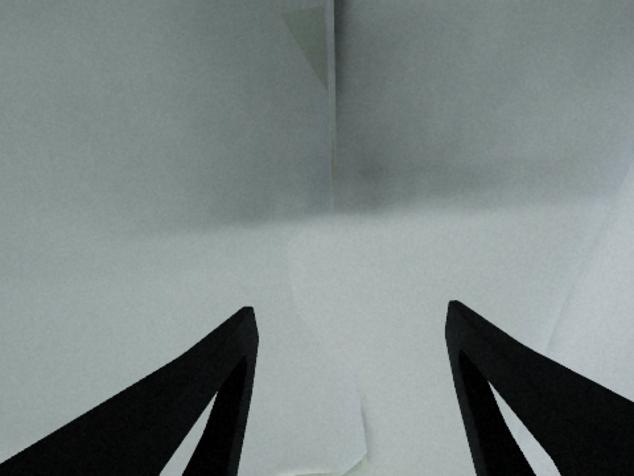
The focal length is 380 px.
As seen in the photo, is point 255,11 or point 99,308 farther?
point 99,308

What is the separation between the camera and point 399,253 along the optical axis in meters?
0.16

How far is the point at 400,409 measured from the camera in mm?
219

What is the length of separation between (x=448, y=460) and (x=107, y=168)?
0.839 feet

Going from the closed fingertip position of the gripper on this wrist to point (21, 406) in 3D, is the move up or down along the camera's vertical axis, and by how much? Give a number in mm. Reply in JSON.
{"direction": "down", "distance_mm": 67}

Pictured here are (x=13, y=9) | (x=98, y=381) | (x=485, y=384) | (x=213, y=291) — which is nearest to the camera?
(x=485, y=384)

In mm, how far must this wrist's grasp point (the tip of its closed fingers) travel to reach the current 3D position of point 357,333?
74

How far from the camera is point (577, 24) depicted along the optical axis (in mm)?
115

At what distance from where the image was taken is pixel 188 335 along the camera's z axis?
0.19 meters

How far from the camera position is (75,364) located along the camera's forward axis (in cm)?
20.6

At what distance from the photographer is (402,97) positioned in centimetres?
13.2

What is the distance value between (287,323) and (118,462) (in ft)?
0.44

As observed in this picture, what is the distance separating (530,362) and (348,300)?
0.360 feet

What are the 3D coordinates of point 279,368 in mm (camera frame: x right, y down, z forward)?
(-19, 68, 203)

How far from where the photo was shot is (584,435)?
0.05 meters

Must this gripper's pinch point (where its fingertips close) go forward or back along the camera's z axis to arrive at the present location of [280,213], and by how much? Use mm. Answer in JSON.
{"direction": "forward", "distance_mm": 37}

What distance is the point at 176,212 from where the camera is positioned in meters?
0.16

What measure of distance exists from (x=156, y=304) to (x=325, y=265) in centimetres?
8.1

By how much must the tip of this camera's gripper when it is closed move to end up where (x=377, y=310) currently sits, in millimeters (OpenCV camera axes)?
(18, 9, 62)

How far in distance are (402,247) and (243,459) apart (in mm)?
176

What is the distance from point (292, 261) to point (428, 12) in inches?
4.18

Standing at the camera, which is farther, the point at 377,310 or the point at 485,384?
the point at 377,310

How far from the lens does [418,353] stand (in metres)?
0.20

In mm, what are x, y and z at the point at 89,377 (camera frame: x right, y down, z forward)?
(-118, 73, 211)

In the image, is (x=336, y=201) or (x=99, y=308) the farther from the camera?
(x=99, y=308)

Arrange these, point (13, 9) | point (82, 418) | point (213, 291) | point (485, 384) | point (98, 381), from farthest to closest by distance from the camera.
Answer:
point (98, 381)
point (213, 291)
point (13, 9)
point (485, 384)
point (82, 418)

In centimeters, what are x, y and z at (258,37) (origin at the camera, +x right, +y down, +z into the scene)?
(-1.8, -6.3, 12.3)
